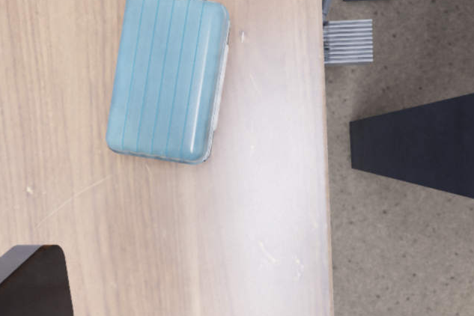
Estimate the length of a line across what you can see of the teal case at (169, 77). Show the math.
True span ≈ 7.6 cm
Edge pixels: (115, 69), (224, 85)
Span in pixels = √((224 − 115)² + (85 − 69)²) = 110 px
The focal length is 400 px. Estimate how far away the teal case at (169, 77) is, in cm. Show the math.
Distance from the camera = focal length × true span ÷ span in pixels = 400 × 7.6 ÷ 110 = 27.6 cm
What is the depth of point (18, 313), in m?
0.063
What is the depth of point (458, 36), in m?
1.206
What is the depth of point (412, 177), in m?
0.734
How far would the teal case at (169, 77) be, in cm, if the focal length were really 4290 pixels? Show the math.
Distance from the camera = focal length × true span ÷ span in pixels = 4290 × 7.6 ÷ 110 = 296.4 cm
